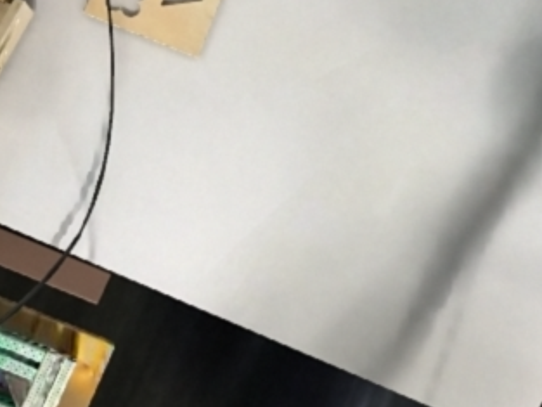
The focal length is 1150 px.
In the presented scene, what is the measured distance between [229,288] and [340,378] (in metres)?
1.167

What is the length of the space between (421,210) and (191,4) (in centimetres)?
35.6

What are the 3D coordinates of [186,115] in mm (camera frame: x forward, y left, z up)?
(1294, 95, 99)

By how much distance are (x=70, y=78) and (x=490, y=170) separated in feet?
1.626

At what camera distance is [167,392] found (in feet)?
7.828

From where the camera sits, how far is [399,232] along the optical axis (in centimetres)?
133.8

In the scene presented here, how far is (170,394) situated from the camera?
238.7 centimetres

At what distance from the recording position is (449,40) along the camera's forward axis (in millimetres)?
1329

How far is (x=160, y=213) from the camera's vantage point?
1299mm

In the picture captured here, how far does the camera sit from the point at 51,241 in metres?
1.284

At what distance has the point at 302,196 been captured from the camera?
1319 mm

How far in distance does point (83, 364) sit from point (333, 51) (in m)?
0.487

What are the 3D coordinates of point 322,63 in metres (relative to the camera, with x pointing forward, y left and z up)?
(1.311, -0.059, 0.161)

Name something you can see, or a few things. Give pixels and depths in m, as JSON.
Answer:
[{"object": "wooden lid", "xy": [182, 21], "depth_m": 1.280}]

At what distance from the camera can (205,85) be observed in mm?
1295
